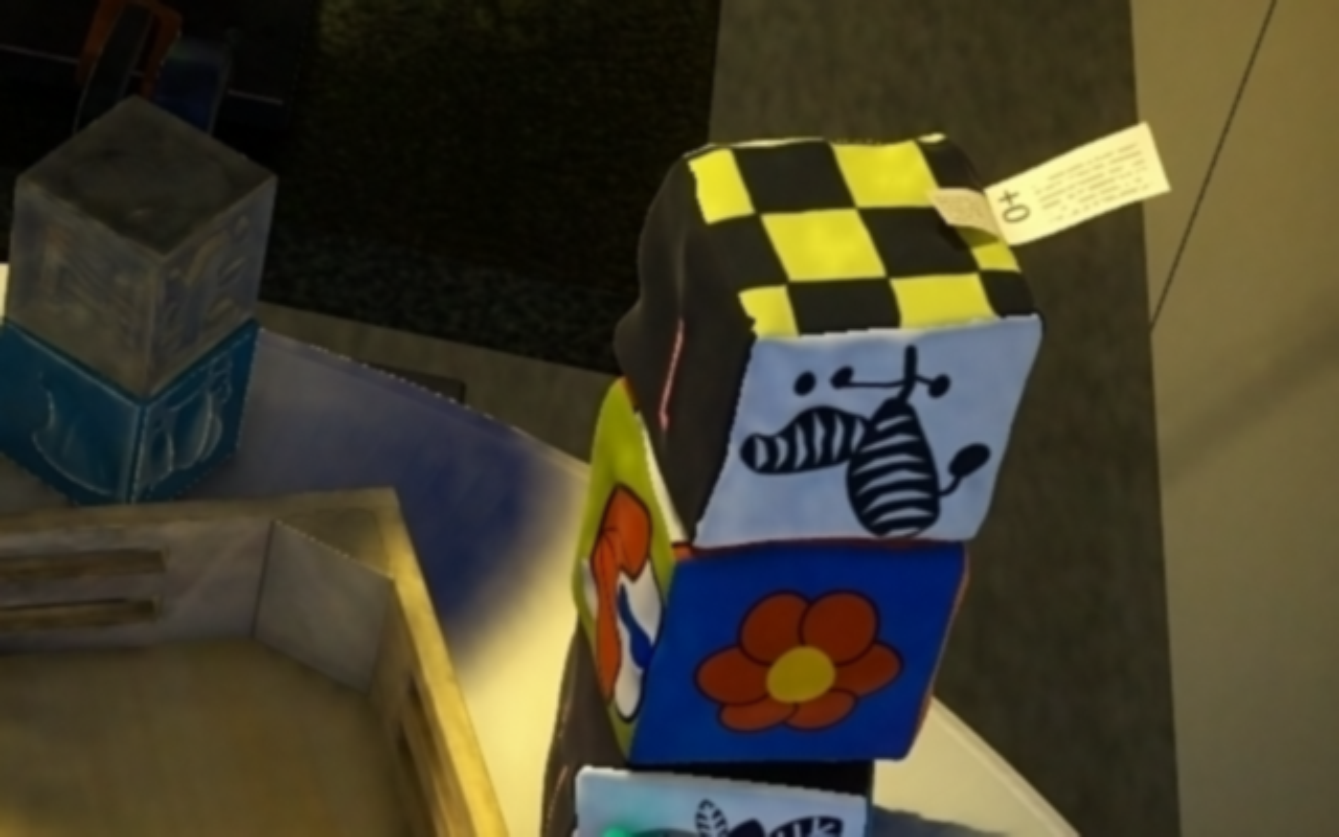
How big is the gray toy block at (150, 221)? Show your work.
Physical size: about 7.5 cm
Opposite edges: (70, 355), (204, 132)
Size in the image = sqrt((204 - 70)^2 + (355 - 132)^2) = 260 px
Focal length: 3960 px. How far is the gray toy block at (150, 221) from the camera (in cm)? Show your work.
Depth = focal length * physical size / size in the image = 3960 * 7.5 / 260 = 114.2 cm
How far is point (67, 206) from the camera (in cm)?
111.2
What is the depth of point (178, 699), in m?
1.13
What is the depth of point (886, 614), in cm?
100.7
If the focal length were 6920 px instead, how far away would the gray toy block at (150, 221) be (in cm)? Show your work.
Depth = focal length * physical size / size in the image = 6920 * 7.5 / 260 = 199.6 cm
